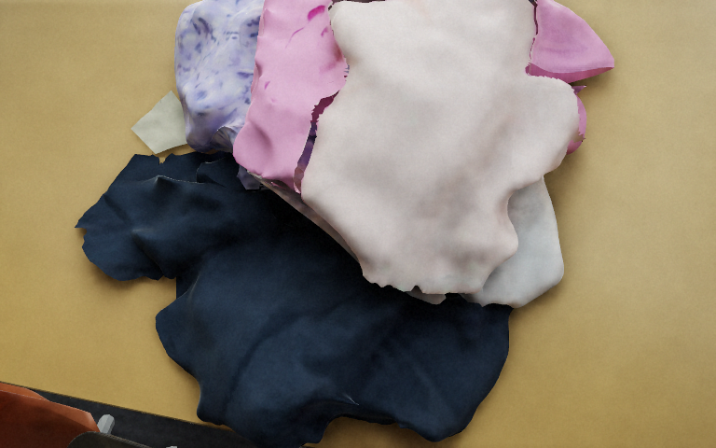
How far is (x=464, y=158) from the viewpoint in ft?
1.604

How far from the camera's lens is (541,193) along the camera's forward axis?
0.560 meters

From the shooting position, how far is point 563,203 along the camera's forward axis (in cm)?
57.2

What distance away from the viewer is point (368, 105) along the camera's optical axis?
0.489 m

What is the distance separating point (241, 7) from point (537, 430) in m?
0.418

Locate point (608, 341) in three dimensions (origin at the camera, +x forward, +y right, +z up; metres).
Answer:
(0.531, 0.182, -0.085)

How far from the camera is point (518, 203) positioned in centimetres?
55.0

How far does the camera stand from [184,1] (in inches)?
28.27

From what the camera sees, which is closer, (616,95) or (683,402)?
(683,402)

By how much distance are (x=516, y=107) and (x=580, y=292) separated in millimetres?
146

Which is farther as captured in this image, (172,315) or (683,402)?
(172,315)

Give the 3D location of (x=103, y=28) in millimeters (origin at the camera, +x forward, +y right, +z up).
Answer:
(727, -253, 194)

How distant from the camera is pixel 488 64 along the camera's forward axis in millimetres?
514

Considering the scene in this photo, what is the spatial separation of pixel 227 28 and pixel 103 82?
0.166 m

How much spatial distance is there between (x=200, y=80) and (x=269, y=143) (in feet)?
0.415

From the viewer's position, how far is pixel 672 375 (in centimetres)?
51.4

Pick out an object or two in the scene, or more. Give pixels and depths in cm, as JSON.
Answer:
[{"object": "pale pink clothing", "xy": [461, 141], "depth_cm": 48.7}]
